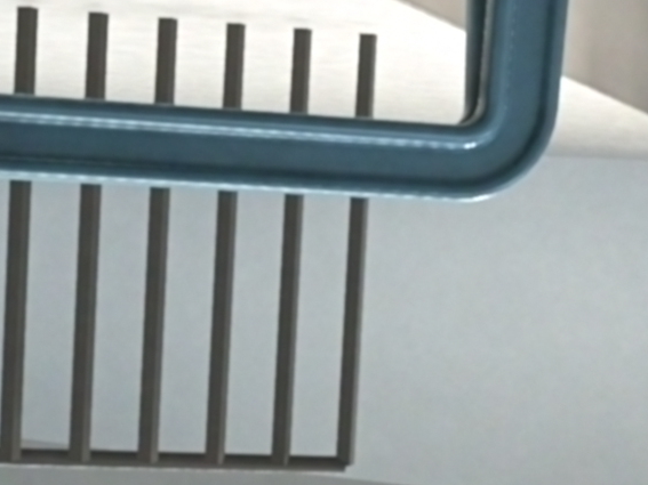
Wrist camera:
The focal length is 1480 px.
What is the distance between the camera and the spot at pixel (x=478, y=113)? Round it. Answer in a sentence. The spot at pixel (x=478, y=113) is at a depth of 23 centimetres.
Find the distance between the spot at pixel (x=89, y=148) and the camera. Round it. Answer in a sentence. In this image, the depth of the spot at pixel (x=89, y=148) is roughly 21 centimetres.
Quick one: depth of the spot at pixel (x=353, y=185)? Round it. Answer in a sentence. By my estimate, the spot at pixel (x=353, y=185) is 22 centimetres from the camera.
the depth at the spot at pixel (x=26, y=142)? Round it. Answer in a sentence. The z-distance from the camera to the spot at pixel (x=26, y=142) is 21 centimetres.
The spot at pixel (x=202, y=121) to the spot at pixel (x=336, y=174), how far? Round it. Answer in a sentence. Between the spot at pixel (x=202, y=121) and the spot at pixel (x=336, y=174), the distance is 2 centimetres.
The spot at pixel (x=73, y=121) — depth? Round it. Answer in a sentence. The spot at pixel (x=73, y=121) is at a depth of 21 centimetres.
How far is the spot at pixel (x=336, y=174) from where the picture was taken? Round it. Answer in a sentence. The spot at pixel (x=336, y=174) has a depth from the camera of 22 centimetres.
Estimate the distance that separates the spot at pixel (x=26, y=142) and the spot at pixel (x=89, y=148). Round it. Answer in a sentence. The spot at pixel (x=26, y=142) and the spot at pixel (x=89, y=148) are 1 centimetre apart.
